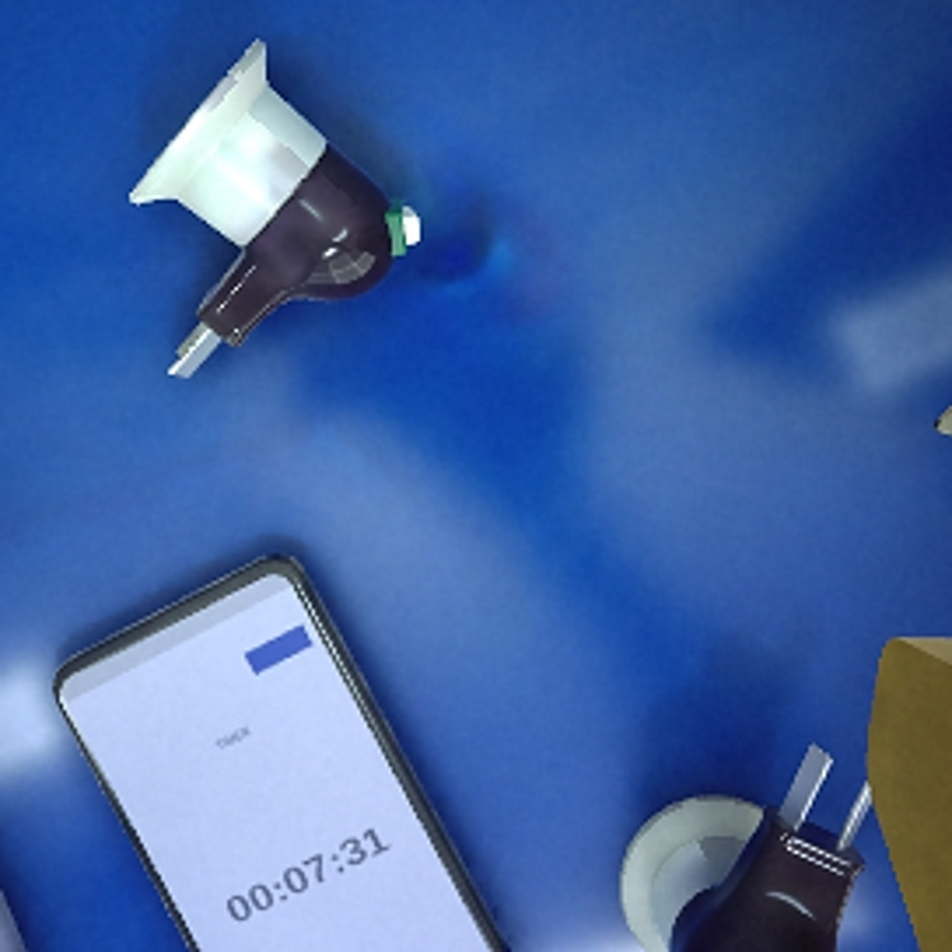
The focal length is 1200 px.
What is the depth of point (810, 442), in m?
0.306
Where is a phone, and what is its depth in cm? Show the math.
Pixel: (232, 761)
Endpoints: (150, 878), (398, 745)
Span in the image = √((398 − 150)² + (878 − 745)²) = 281 px
Physical span ≈ 7.4 cm
Distance from the camera = focal length × physical span / span in the image = 1200 × 7.4 / 281 = 31.6 cm
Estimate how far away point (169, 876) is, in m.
0.312
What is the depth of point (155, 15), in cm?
31.2
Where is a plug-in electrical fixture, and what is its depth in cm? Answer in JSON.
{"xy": [278, 218], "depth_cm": 27.6}
